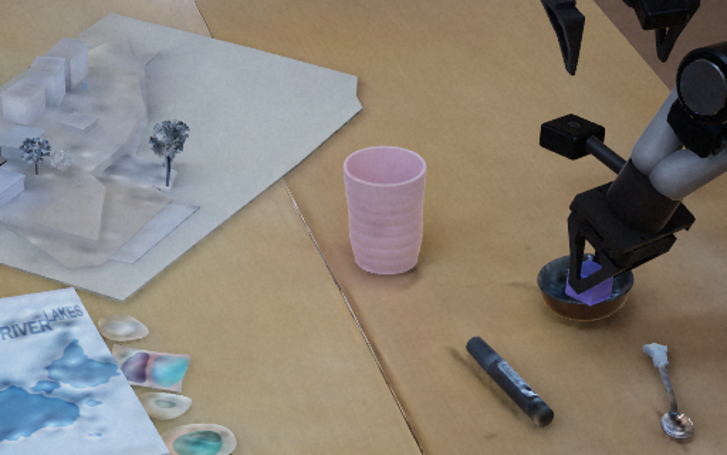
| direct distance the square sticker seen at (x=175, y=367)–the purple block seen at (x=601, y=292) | 0.38m |
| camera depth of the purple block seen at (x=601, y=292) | 2.13m |
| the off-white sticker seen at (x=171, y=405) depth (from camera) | 2.10m |
